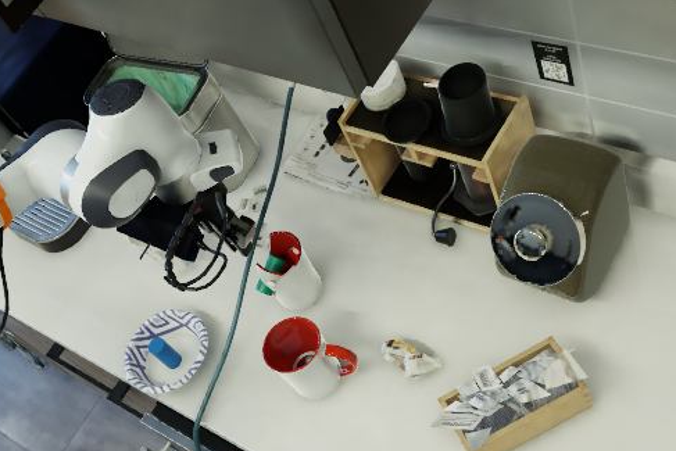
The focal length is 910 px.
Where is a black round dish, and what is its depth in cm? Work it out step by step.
Position in the image: (407, 131)
Edge pixels: (381, 120), (430, 120)
Apparent size = 430 - 381 = 49 px
Real size ≈ 7.4 cm
Distance from the camera = focal length * real size / apparent size = 910 * 7.4 / 49 = 137.4 cm
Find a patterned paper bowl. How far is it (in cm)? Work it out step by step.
Position in the image: (151, 373)
Edge pixels: (140, 389), (192, 312)
Apparent size = sqrt((192 - 140)^2 + (389 - 312)^2) = 93 px
Real size ≈ 15.0 cm
Distance from the camera = focal length * real size / apparent size = 910 * 15.0 / 93 = 146.8 cm
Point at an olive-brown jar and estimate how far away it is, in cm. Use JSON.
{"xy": [603, 178], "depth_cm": 117.0}
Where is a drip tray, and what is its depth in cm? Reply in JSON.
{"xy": [65, 243], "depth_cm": 172.4}
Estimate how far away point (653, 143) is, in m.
1.233
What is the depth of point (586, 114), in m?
1.260
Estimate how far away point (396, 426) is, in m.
1.302
